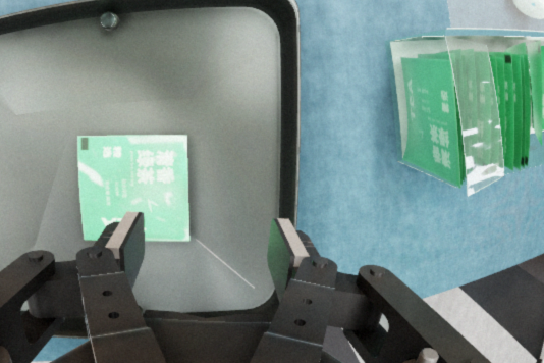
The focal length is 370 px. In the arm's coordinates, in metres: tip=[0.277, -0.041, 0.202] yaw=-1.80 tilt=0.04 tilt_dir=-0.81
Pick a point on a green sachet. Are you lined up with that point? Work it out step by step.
Green sachet: pixel (114, 171)
Spot straight below the gripper: (204, 167)
Error right in the image ≈ -0.071 m
Error up in the image ≈ -0.004 m
Image right, in the arm's axes = (cos(yaw), sin(yaw)) = (cos(-1.80), sin(-1.80)) = (-0.227, -0.974)
Image up, in the arm's axes = (-sin(yaw), cos(yaw)) = (0.974, -0.227)
Move = error right × image right + error up × image up = -0.071 × (-0.227, -0.974) + (-0.004) × (0.974, -0.227) = (0.012, 0.070) m
Goal = tip + move = (0.277, -0.041) + (0.012, 0.070) = (0.289, 0.029) m
Distance to move = √(0.012² + 0.070²) = 0.071 m
Lined up (within 0.02 m)? 0.071 ≥ 0.02, so no
